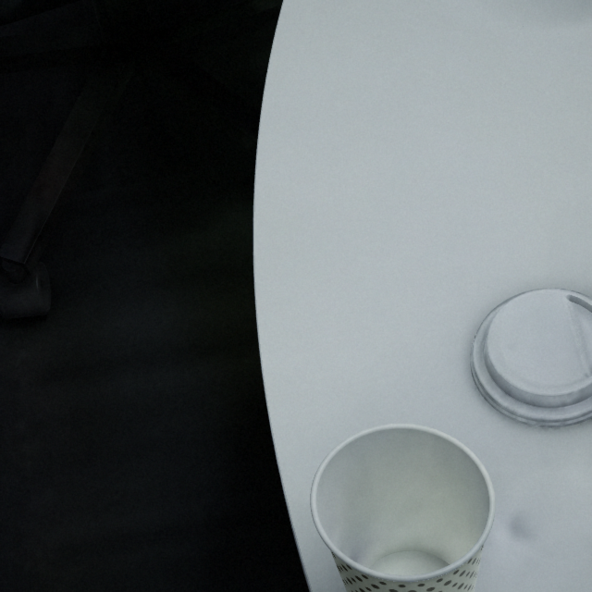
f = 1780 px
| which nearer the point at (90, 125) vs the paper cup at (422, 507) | The paper cup at (422, 507) |
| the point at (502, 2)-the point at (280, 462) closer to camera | The point at (280, 462) |
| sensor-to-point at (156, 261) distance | 2.03 m |
